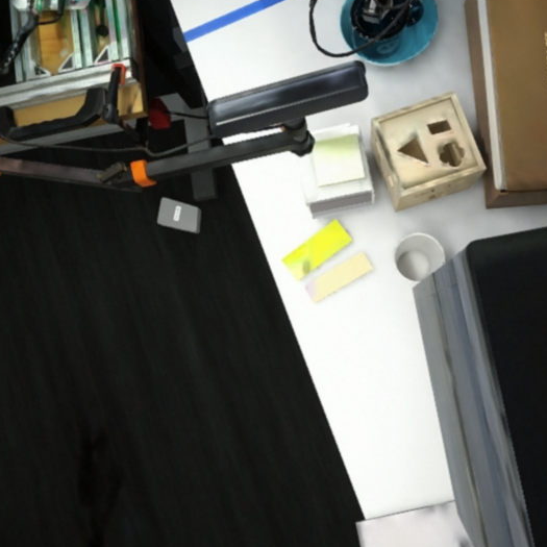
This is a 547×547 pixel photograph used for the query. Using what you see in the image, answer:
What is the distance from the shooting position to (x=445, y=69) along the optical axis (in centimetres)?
107.2

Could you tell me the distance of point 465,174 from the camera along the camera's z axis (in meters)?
0.910

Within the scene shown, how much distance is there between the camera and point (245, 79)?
1.133 m

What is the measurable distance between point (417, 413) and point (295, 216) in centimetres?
42.2

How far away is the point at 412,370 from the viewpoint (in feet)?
3.399

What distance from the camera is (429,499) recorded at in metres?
1.013

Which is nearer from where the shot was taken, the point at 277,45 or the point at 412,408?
the point at 412,408

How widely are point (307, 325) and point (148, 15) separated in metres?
0.839

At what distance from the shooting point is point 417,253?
3.446ft

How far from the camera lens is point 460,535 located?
993 mm

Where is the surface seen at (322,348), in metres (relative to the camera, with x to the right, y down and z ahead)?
(0.091, 0.138, 1.064)

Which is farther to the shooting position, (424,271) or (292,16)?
(292,16)

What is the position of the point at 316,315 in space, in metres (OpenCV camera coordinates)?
(0.080, 0.077, 1.071)

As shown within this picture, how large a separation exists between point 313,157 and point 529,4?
16.81 inches

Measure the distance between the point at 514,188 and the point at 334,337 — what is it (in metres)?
0.402

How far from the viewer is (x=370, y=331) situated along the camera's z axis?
1.053m
